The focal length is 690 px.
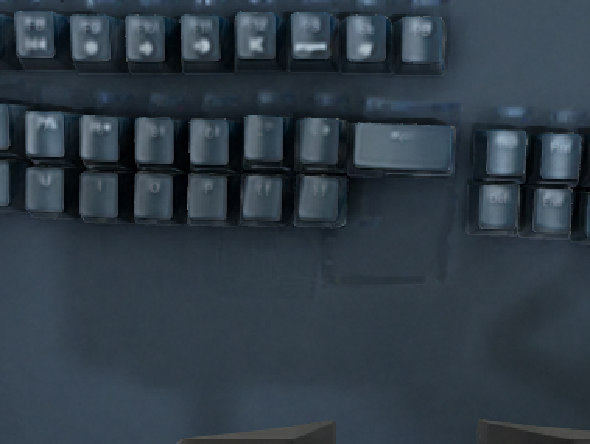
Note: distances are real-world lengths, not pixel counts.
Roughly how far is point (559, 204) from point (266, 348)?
4.40 inches

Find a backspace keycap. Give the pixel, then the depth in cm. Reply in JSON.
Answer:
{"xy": [399, 144], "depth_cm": 22.5}

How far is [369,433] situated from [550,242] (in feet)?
0.303

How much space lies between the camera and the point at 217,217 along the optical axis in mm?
235

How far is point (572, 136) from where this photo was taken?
218 millimetres

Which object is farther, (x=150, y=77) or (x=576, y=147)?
(x=150, y=77)

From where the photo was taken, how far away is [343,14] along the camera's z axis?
0.235 meters

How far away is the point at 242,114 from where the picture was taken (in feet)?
0.791

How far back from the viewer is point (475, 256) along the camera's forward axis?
0.774ft

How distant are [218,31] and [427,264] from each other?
0.104 meters

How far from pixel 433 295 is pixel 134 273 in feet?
0.342

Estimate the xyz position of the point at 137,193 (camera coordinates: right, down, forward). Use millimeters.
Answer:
(-52, -9, 237)

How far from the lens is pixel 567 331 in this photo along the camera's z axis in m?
0.234

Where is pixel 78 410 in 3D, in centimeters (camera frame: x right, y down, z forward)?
(-7.5, 6.6, 25.5)

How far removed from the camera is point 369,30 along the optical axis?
0.224 m

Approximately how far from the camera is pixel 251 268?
0.802 ft
